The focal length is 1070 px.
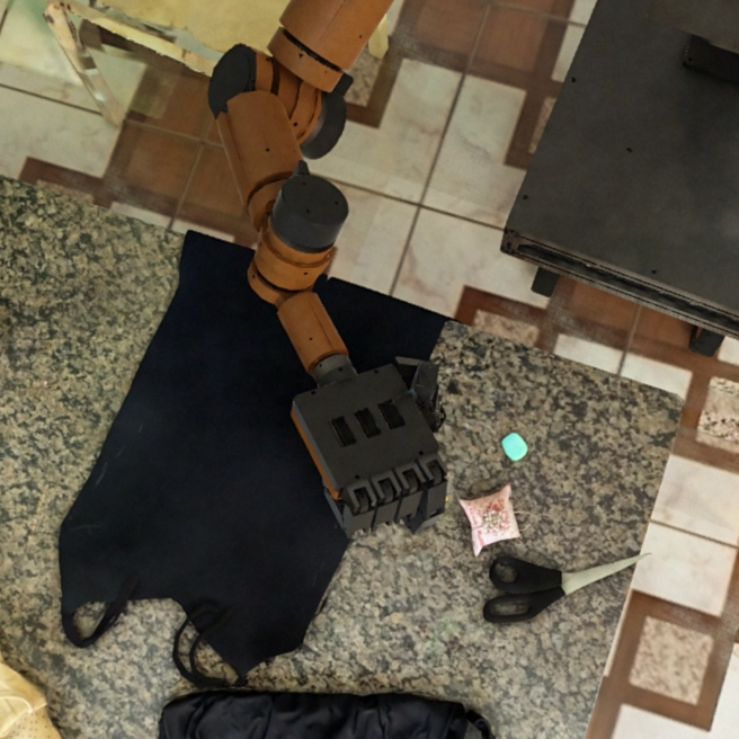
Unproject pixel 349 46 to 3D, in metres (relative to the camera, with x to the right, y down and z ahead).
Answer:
(-0.024, -0.394, 1.330)

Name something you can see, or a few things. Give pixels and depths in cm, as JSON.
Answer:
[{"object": "pink pincushion", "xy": [501, 517], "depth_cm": 128.9}, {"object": "black-handled scissors", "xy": [564, 582], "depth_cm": 128.5}]

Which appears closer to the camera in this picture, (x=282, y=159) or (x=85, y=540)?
(x=282, y=159)

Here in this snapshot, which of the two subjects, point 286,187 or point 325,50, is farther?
point 325,50

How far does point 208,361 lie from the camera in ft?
4.49

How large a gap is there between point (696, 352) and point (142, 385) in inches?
47.55

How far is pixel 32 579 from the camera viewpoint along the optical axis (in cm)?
132.0

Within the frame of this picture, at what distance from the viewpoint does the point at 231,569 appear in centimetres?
130.0

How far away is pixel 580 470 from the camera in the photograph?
4.333 feet

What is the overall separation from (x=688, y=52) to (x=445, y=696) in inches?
49.11

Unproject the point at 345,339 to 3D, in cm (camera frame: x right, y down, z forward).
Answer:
(-3.1, -3.7, 136.1)

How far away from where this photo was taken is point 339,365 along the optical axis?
3.882 feet

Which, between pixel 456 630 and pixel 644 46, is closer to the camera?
pixel 456 630

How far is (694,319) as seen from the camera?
1.93 metres

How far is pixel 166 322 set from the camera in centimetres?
138.7

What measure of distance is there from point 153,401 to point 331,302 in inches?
10.23

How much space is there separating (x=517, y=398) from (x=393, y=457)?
0.881 feet

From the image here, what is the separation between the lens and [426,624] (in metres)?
1.28
